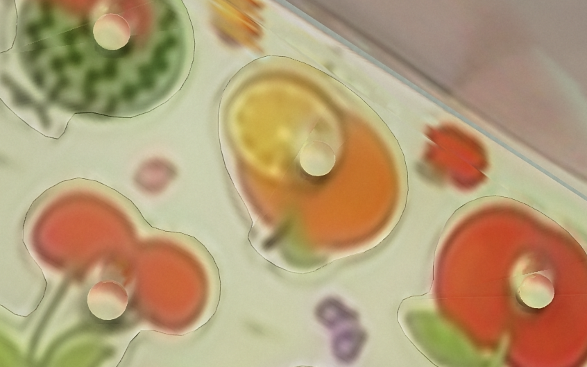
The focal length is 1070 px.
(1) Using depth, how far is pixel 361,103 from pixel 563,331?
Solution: approx 3.7 inches
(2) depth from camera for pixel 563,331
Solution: Approximately 13.0 inches.
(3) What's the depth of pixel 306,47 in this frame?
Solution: I'd estimate 13.2 inches.
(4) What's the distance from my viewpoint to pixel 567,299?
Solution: It's roughly 13.2 inches from the lens.
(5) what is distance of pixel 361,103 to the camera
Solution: Around 13.2 inches.
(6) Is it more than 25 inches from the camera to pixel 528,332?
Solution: no
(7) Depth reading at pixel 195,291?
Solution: Its depth is about 11.7 inches.
